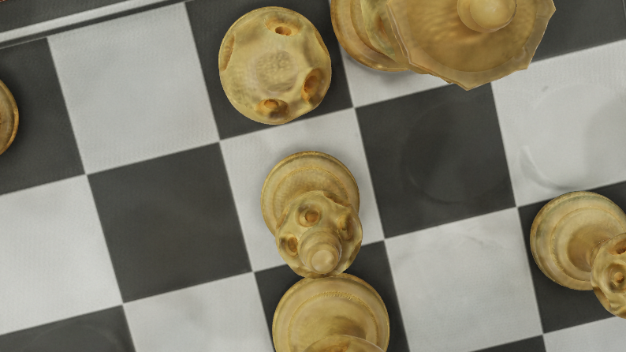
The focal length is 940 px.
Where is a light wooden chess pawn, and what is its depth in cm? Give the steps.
Location: (588, 235)
Endpoints: (583, 290), (625, 214)
Size in pixels = sqrt((625 - 583)**2 + (290 - 214)**2) = 87 px
Real size ~ 2.4 cm
Depth = focal length * real size / size in pixels = 940 * 2.4 / 87 = 25.9 cm
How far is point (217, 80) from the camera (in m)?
0.267
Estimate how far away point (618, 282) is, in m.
0.228
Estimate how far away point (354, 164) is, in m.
0.272
